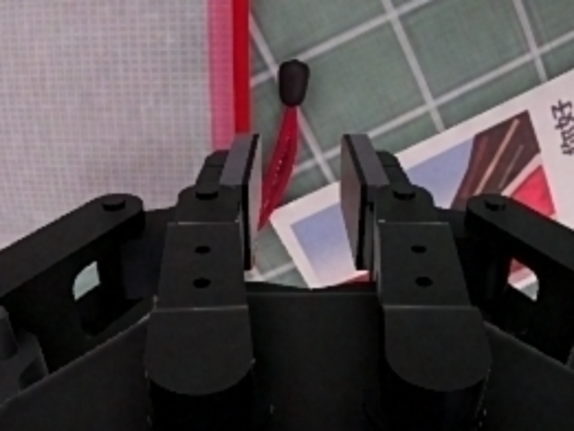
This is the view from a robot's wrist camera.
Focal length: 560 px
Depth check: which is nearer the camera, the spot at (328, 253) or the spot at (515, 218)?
The spot at (515, 218)
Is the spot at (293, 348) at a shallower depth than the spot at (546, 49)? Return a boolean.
True
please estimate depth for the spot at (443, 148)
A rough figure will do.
Approx. 0.22 metres
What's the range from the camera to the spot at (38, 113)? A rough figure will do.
Approx. 0.20 metres
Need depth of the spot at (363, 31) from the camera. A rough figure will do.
Approx. 0.20 metres
